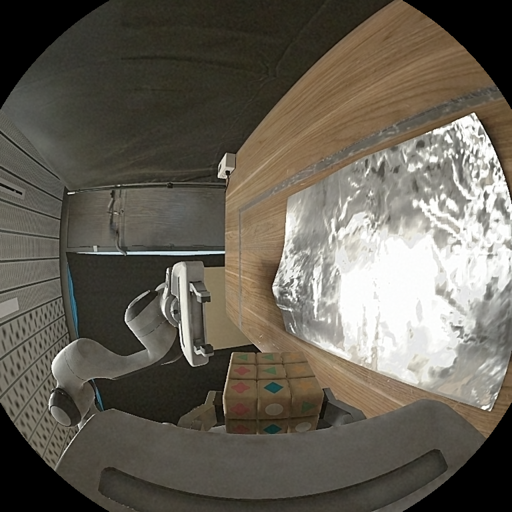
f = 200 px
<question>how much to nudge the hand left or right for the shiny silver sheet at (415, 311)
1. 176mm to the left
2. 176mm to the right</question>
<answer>2. 176mm to the right</answer>
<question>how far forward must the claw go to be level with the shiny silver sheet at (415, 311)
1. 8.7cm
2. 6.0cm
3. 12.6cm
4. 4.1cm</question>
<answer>2. 6.0cm</answer>
